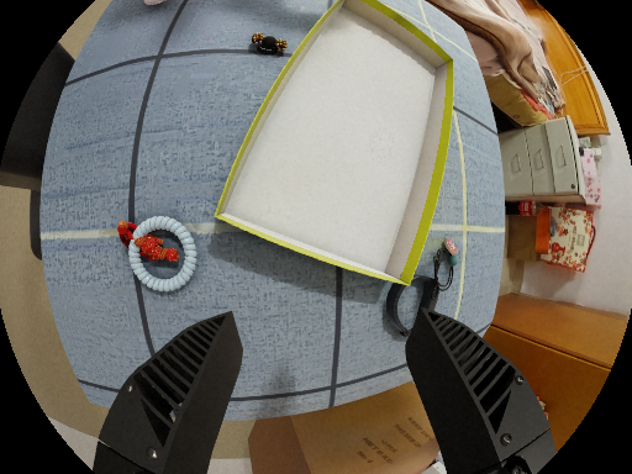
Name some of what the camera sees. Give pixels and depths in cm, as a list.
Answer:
- orange box [547,233]: 83.3 cm
- gift bag [564,248]: 75.1 cm
- blue spiral hair tie [188,262]: 14.1 cm
- drink bottle [535,206]: 86.0 cm
- shallow rectangular box [321,126]: 17.1 cm
- black fitness band [394,290]: 19.5 cm

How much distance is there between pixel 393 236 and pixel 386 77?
17.1 cm

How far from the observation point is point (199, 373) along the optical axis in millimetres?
49

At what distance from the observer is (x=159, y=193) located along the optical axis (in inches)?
5.41

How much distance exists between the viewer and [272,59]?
15.3 centimetres

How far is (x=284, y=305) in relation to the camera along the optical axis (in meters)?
0.173

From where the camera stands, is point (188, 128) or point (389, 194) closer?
point (188, 128)

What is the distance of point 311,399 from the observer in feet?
0.616

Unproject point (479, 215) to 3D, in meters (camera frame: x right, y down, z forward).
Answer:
(0.221, -0.029, 0.245)

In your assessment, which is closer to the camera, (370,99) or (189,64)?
(189,64)

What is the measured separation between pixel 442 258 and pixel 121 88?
0.371 metres

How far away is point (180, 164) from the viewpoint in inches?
5.55

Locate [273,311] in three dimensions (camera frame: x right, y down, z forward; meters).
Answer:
(-0.034, 0.060, 0.170)

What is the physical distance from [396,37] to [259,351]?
1.243ft

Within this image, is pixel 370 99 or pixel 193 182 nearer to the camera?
pixel 193 182

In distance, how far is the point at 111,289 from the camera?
0.415 feet

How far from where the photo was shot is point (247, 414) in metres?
0.168

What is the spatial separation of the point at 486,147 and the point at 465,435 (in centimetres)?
36.0
